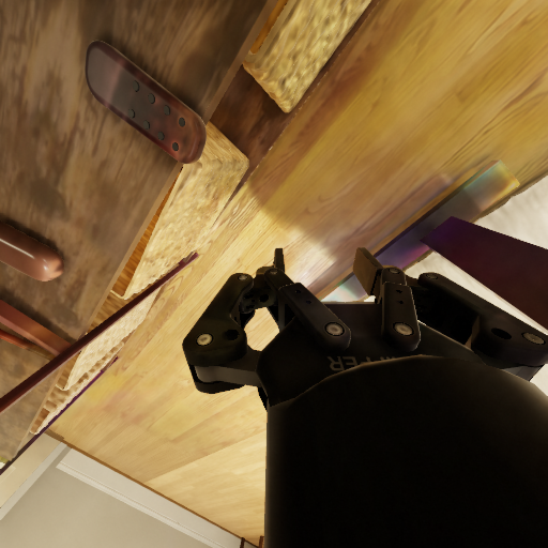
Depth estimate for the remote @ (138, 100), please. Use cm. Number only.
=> 18.0
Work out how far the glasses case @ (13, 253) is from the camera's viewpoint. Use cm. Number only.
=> 27.3
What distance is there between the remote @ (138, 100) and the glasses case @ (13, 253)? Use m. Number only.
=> 0.269
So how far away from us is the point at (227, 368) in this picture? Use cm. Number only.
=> 8.0
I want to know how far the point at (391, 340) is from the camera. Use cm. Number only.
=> 7.7
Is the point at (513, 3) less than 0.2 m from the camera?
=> no
